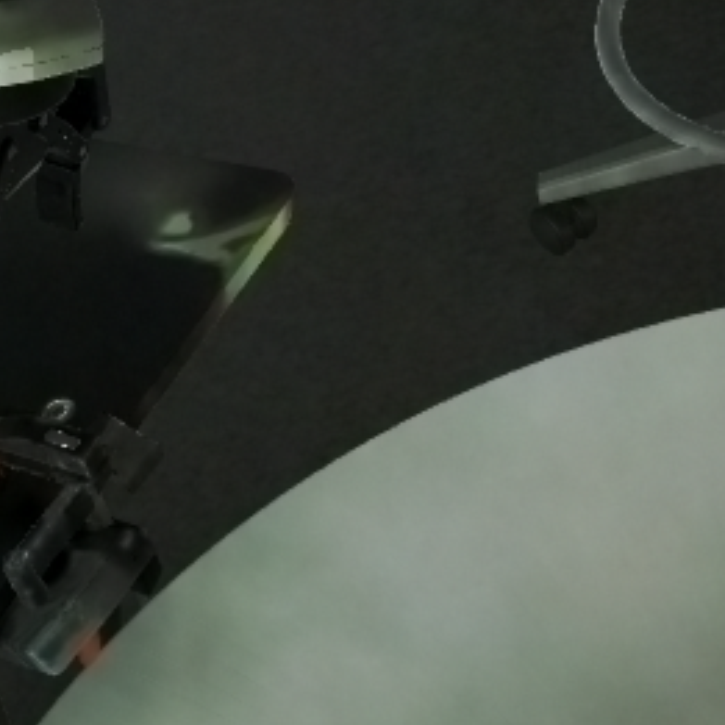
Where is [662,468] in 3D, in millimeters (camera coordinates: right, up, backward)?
(165, -58, -1519)

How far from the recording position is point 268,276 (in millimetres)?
2885

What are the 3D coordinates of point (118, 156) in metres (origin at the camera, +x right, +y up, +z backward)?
(-0.159, 0.133, -1.748)

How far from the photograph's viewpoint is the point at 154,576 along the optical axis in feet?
5.086

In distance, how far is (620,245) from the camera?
9.158 feet

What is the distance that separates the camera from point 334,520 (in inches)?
60.99

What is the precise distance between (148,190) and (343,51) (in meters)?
1.462

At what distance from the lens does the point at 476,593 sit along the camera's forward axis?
148.5 cm

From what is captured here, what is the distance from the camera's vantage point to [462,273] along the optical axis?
2817 mm

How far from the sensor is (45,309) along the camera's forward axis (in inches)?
65.04

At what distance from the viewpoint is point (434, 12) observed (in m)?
3.163

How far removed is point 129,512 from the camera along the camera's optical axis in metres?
2.672

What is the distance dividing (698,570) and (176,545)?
1.220 m

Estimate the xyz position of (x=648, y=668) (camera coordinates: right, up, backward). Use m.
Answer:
(0.147, -0.157, -1.421)
